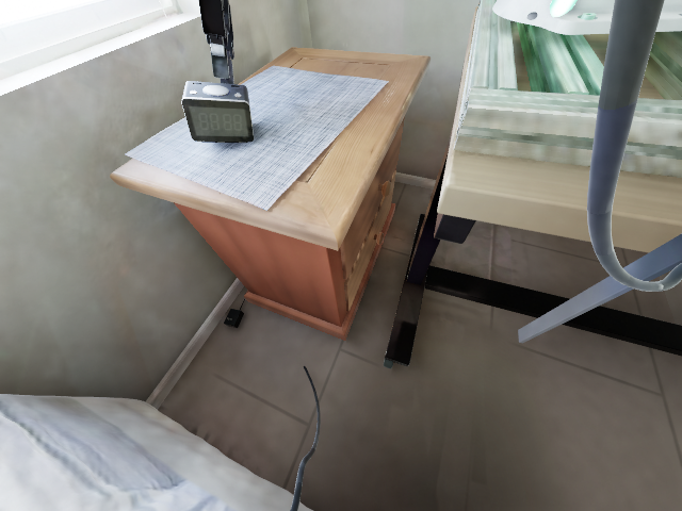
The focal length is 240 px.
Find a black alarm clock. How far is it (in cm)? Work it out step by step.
Position in the image: (222, 108)
Edge pixels: (217, 83), (217, 142)
Size in pixels = 142 - 83 = 59 px
Physical size ~ 9.7 cm
Depth = focal length * physical size / size in pixels = 240 * 9.7 / 59 = 39.5 cm
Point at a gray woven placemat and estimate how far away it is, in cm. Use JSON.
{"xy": [310, 103], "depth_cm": 50.4}
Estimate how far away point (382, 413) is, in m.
0.700
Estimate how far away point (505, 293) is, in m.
0.770
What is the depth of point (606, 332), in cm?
68.7
